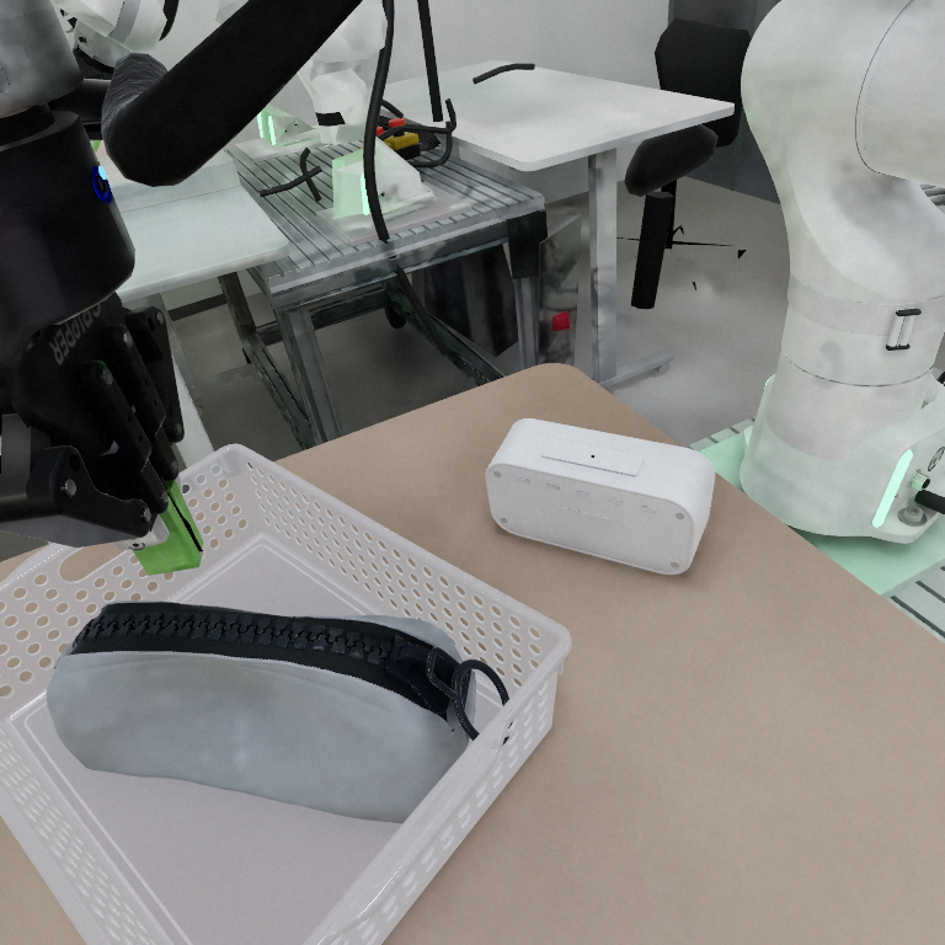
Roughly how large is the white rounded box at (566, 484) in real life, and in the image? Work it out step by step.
True span: about 13.8 cm
Edges: (489, 465), (708, 519)
Span in the image = sqrt((708 - 489)^2 + (519 - 465)^2) = 226 px
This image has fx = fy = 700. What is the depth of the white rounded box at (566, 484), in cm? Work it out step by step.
Distance from the camera = focal length * true span / span in the image = 700 * 13.8 / 226 = 42.7 cm
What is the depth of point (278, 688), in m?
0.322
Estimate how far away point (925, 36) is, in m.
0.388
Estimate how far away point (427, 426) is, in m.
0.603
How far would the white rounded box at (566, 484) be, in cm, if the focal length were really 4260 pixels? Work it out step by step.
Distance from the camera = focal length * true span / span in the image = 4260 * 13.8 / 226 = 260.1 cm
